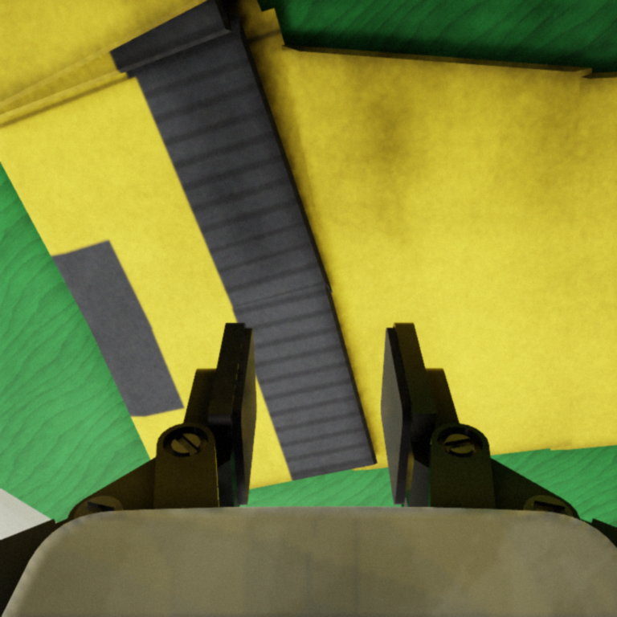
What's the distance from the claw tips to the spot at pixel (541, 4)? 11.7 cm
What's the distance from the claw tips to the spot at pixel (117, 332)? 7.5 cm
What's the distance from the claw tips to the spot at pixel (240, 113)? 7.4 cm
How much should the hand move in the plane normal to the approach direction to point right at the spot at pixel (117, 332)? left 6.6 cm, down 1.1 cm
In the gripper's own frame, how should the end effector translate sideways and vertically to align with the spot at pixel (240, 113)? left 2.2 cm, up 6.0 cm
